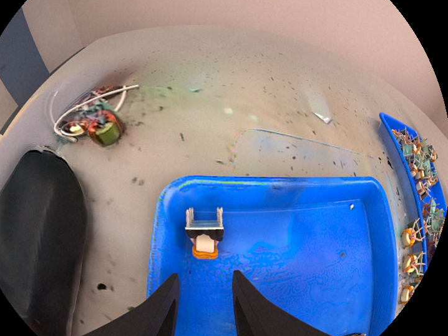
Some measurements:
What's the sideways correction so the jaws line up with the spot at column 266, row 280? Right: 5.0 cm.
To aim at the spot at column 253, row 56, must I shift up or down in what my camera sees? Up.
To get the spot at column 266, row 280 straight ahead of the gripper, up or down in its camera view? Down.
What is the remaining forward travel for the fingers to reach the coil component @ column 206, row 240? 3.1 cm.
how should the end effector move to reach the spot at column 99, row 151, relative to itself Left: 13.8 cm, up: 6.2 cm, forward: 11.7 cm.
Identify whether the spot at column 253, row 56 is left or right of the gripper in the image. Right.
